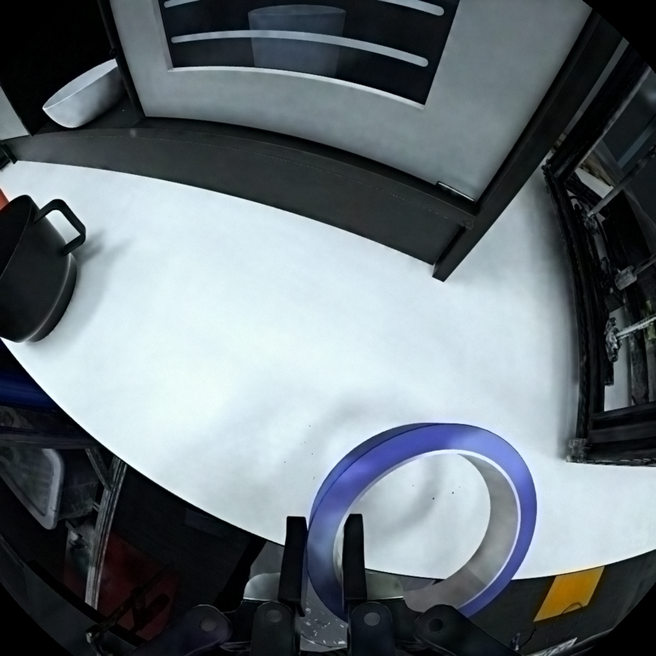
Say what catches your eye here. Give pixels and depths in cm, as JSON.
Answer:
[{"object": "white bowl", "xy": [113, 87], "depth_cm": 16.5}, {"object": "blue tape roll", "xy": [514, 502], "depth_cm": 8.6}, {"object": "black cup", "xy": [31, 249], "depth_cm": 13.0}]

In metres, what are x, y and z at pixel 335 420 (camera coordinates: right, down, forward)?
(0.005, 0.062, 0.184)

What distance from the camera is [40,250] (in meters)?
0.142

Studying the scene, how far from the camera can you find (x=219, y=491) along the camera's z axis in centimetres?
16.1

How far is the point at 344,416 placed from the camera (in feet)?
0.609

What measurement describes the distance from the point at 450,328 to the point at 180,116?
284mm

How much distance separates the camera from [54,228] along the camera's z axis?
16.7 centimetres

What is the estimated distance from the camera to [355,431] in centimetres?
18.3

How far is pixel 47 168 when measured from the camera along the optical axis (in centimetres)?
26.7

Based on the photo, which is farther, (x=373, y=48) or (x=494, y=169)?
(x=494, y=169)

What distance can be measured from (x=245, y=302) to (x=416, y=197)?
5.55 inches

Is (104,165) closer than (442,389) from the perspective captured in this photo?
No

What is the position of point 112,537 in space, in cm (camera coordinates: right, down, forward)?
(-93.0, 90.3, 74.3)

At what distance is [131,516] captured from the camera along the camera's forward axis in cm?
80.0

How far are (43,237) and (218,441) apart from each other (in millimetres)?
225

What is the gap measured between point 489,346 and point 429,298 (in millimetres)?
66

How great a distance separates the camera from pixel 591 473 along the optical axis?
0.174m

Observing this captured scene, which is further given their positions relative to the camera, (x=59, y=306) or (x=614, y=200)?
(x=614, y=200)
